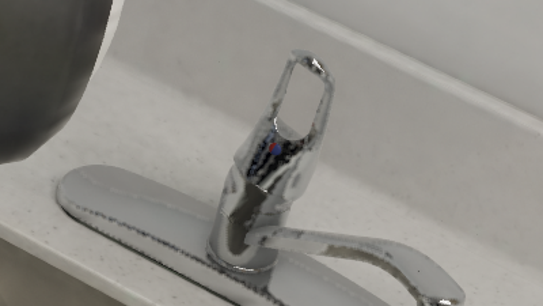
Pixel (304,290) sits 1.28 metres from the camera.
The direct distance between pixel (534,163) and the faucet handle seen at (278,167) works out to 0.19 metres.
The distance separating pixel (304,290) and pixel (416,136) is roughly 0.15 metres.
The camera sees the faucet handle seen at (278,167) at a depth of 1.24 metres.
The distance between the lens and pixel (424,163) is 1.38 metres.
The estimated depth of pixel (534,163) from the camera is 1.34 metres.
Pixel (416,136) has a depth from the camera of 1.37 metres.
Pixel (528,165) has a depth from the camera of 1.34 metres.
